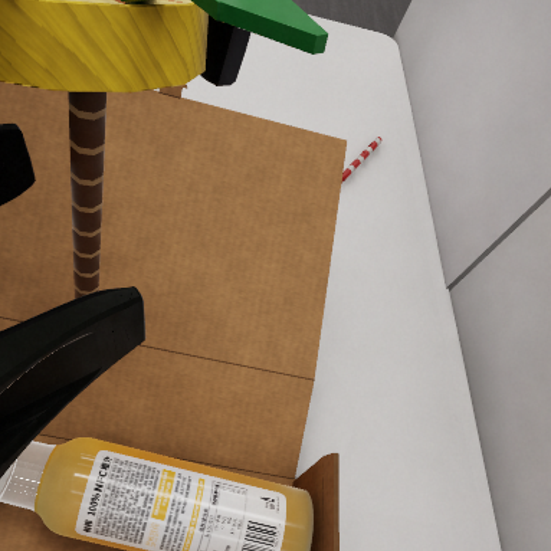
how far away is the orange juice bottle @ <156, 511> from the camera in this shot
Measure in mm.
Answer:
235 millimeters.
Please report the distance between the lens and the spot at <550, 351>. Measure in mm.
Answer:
Close to 343 millimeters.
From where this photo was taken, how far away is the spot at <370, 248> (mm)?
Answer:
Roughly 473 millimeters from the viewpoint.
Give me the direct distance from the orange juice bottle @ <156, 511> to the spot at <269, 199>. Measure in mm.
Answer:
Roughly 204 millimeters in a straight line.
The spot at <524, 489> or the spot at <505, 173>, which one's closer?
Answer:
The spot at <524, 489> is nearer.
